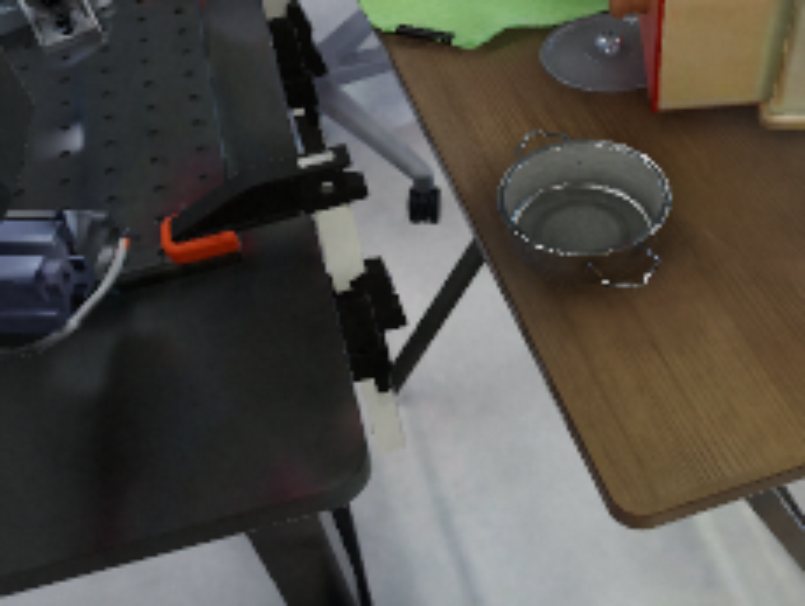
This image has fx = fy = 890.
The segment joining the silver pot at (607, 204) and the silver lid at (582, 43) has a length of 170 millimetres.
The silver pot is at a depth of 550 millimetres.
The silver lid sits 650 millimetres from the camera.
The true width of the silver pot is 95 millimetres.
